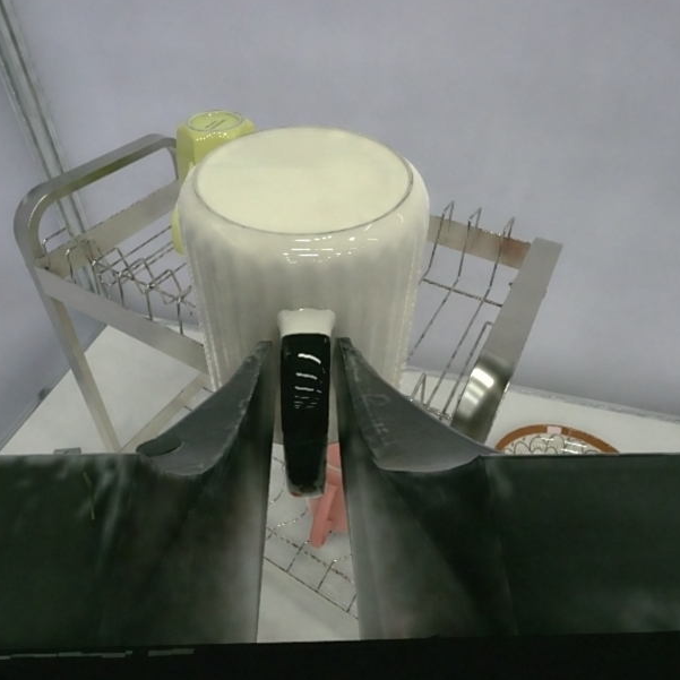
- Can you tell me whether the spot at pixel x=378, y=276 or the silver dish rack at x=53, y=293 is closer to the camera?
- the spot at pixel x=378, y=276
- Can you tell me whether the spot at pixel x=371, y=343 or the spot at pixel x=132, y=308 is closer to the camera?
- the spot at pixel x=371, y=343
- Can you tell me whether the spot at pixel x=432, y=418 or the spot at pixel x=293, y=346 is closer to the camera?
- the spot at pixel x=432, y=418
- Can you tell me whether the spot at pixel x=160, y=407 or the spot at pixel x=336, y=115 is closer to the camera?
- the spot at pixel x=336, y=115
